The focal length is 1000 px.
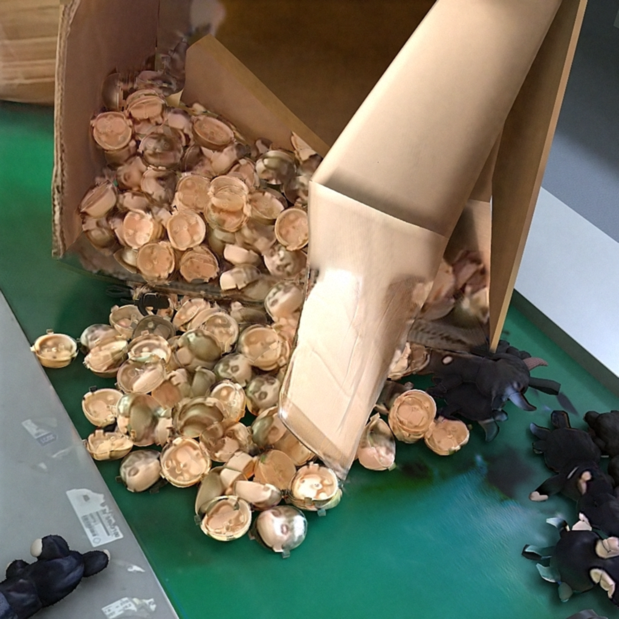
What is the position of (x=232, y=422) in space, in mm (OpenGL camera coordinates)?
(-84, -123, -1095)

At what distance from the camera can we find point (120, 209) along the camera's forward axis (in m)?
1.298

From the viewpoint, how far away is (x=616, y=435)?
116.1cm

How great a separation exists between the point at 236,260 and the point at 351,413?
10.63 inches

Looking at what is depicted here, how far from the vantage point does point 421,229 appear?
120.1cm

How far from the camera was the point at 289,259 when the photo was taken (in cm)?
123.6

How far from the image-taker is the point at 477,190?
1.558 m

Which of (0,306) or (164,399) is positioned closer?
(164,399)

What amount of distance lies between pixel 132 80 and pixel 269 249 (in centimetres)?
40.3

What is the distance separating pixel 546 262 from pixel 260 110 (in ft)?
1.599

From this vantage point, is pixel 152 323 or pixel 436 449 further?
pixel 152 323

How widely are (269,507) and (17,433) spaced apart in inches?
11.19

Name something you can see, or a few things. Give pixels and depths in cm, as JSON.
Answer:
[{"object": "plush bull", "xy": [574, 565], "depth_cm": 101.3}]

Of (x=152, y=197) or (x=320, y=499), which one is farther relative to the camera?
(x=152, y=197)

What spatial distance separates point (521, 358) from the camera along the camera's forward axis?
125.2 cm

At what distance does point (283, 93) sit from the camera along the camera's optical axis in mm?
1564

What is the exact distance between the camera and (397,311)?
1.176m

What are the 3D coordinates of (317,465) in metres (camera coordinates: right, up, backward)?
(0.009, -0.167, -1.072)
